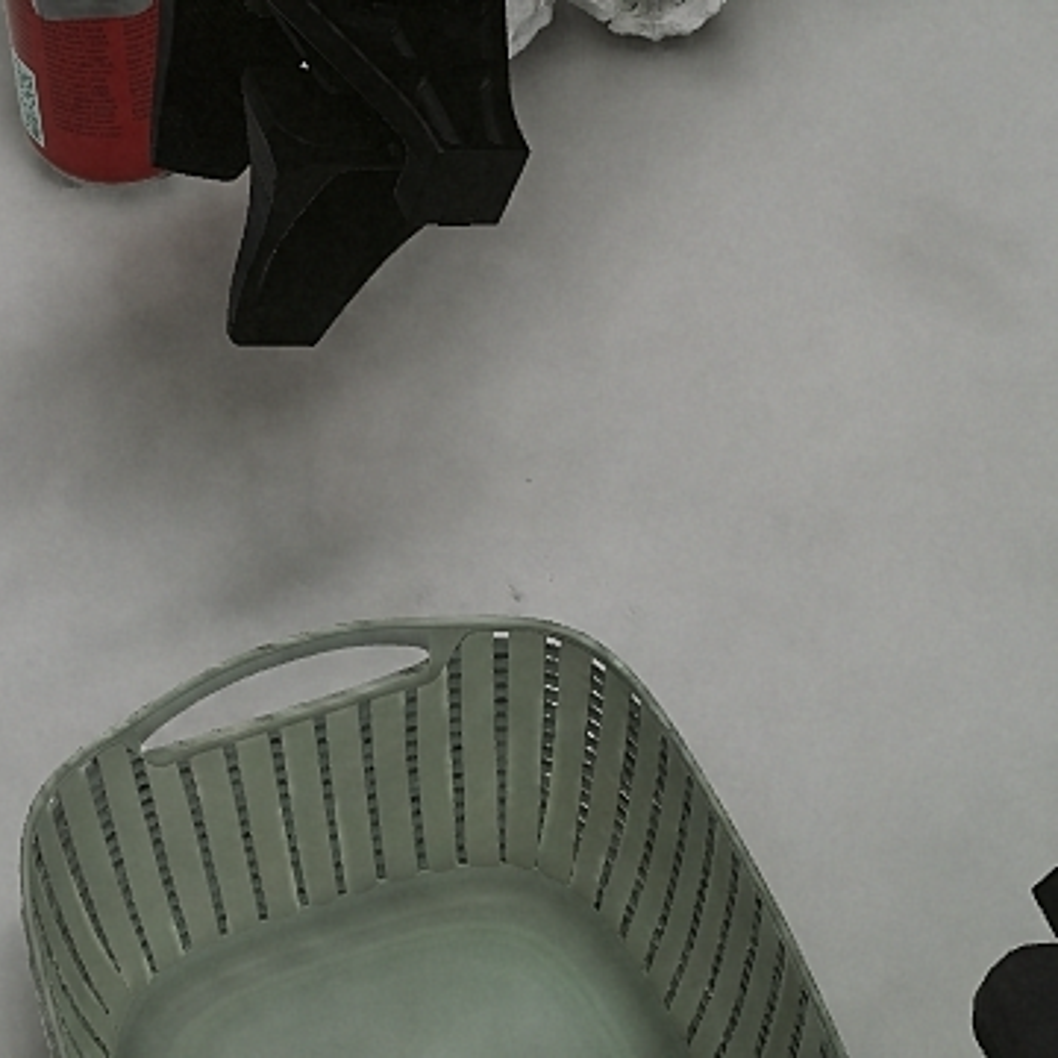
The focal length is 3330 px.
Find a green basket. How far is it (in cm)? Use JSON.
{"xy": [377, 985], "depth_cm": 80.2}
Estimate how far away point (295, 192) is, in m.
0.66
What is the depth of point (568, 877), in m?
0.80
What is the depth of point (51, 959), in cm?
74.9
